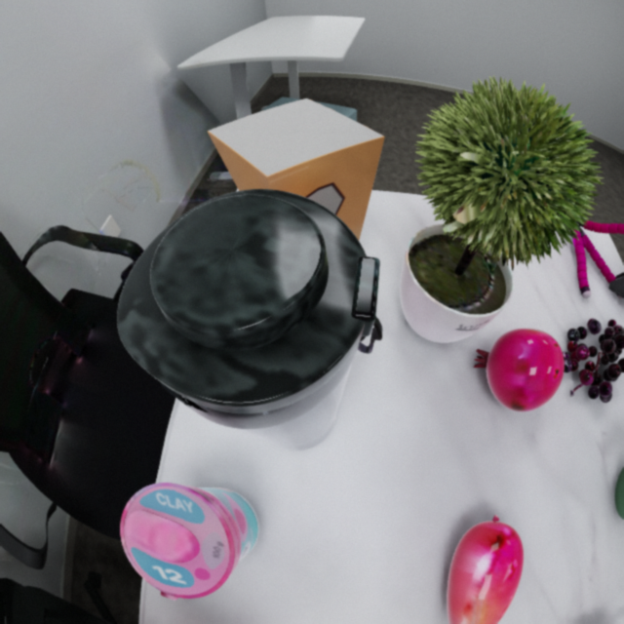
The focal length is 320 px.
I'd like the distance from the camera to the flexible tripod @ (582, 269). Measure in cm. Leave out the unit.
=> 31.9
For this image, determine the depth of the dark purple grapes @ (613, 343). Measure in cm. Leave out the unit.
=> 23.7
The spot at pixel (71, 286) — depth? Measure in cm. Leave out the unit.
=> 80.7
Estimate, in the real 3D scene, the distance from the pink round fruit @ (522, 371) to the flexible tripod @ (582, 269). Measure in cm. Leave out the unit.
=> 25.6
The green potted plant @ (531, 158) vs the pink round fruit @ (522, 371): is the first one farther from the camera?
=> No.
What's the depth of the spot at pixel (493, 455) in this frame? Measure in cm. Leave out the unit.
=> 23.6
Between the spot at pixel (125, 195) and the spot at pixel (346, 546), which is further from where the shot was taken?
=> spot at pixel (125, 195)
